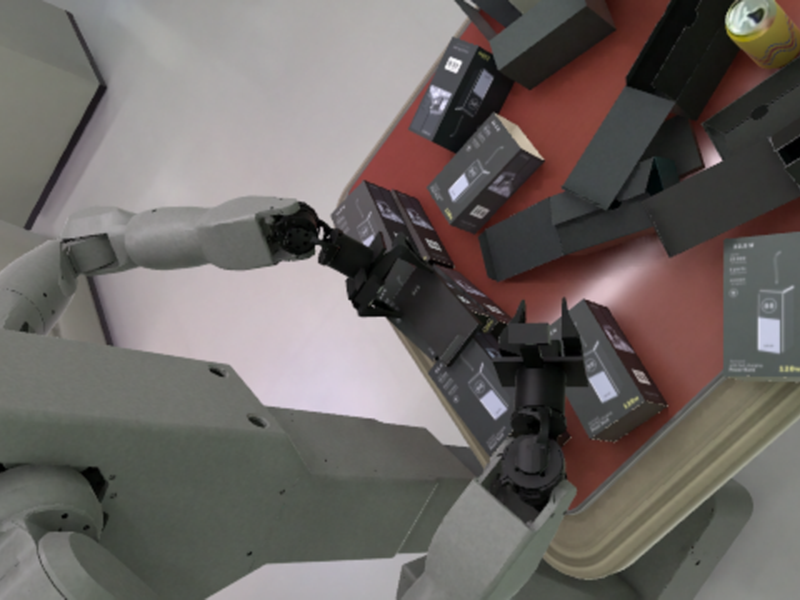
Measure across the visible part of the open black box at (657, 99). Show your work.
True size ≈ 11.0 cm
Endpoints: (625, 81), (691, 119)
Size in pixels = √((691 - 625)² + (119 - 81)²) = 76 px
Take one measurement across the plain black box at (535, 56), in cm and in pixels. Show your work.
True size ≈ 13.7 cm
Endpoints: (535, 5), (535, 86)
Size in pixels = 86 - 5 = 81 px
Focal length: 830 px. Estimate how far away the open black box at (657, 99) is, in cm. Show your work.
Depth = focal length × true size / size in pixels = 830 × 11.0 / 76 = 120.1 cm
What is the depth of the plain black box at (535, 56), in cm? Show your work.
Depth = focal length × true size / size in pixels = 830 × 13.7 / 81 = 140.4 cm
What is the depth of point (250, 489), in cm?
107.9
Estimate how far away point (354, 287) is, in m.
1.30
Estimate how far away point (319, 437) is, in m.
1.26
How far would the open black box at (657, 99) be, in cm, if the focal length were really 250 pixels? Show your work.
Depth = focal length × true size / size in pixels = 250 × 11.0 / 76 = 36.2 cm
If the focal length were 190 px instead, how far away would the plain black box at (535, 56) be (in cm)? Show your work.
Depth = focal length × true size / size in pixels = 190 × 13.7 / 81 = 32.1 cm
